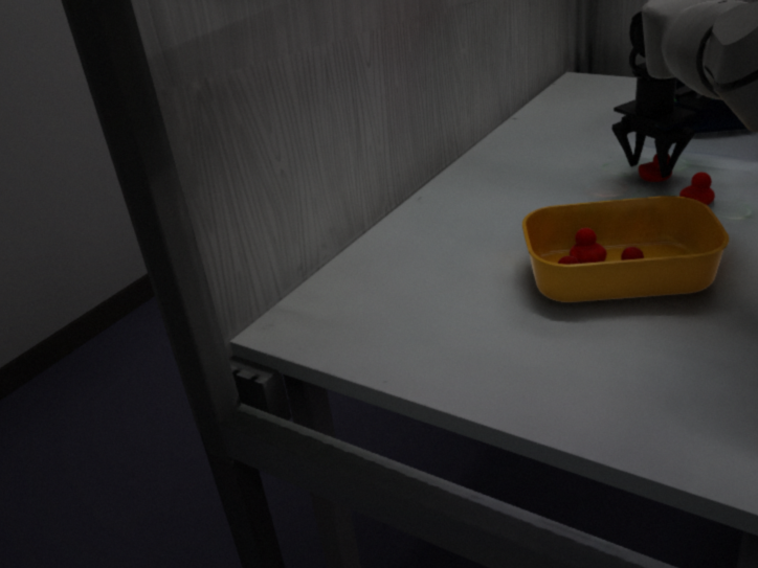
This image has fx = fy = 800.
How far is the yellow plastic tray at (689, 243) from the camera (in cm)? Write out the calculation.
Actual size ≈ 24.4 cm
Edge pixels: (529, 256), (728, 240)
Size in the image = √((728 − 529)² + (256 − 240)²) = 200 px
Depth = focal length × actual size ÷ size in the image = 800 × 24.4 ÷ 200 = 97.6 cm
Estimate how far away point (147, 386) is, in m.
2.20
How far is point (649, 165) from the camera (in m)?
1.27
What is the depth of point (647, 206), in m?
1.09
